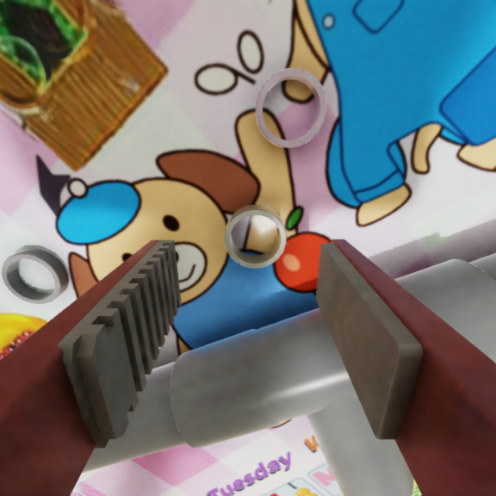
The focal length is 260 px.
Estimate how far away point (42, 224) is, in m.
0.11
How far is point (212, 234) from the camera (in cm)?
11.0
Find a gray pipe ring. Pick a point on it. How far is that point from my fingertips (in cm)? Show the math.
Where the fingertips would meet: at (248, 272), depth: about 7.5 cm
Gray pipe ring: at (250, 263), depth: about 10.5 cm
Ahead = object depth - fingertip depth = 10.5 - 7.5 = 3.0 cm
Right of the fingertips: about 0.1 cm
Down from the fingertips: about -0.1 cm
Straight-line distance = sqrt(ahead^2 + right^2 + down^2) = sqrt(3.0^2 + 0.1^2 + (-0.1)^2) = 3.0 cm
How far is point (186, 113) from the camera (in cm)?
9.4
